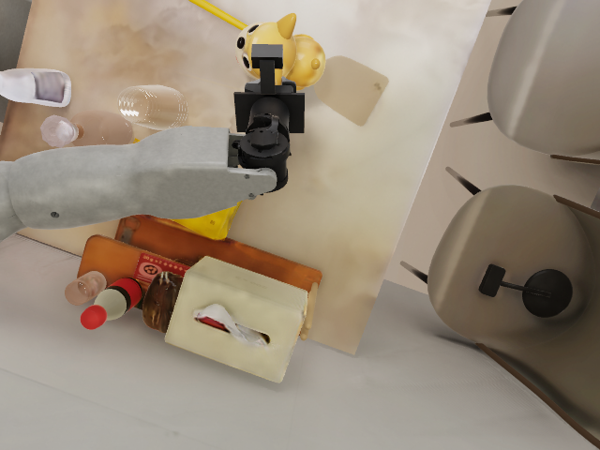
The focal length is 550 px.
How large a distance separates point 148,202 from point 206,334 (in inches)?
9.85

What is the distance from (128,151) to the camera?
2.274ft

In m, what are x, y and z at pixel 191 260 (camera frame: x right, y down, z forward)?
(-0.211, 0.069, 1.066)

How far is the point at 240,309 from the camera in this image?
830 mm

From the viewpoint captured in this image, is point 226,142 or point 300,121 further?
point 300,121

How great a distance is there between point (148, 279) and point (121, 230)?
0.593 ft

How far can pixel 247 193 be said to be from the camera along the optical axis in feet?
2.27

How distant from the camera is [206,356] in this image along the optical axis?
84.8 centimetres

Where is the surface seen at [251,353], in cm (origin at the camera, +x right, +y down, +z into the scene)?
(-7.4, 19.8, 84.0)

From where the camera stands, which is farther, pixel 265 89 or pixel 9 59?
pixel 9 59

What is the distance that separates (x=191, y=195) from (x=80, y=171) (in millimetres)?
139

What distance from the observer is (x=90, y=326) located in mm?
802

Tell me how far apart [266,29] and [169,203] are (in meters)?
0.33

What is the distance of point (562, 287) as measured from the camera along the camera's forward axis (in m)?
1.33

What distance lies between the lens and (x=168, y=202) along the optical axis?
694 mm

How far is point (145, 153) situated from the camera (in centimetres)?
68.5
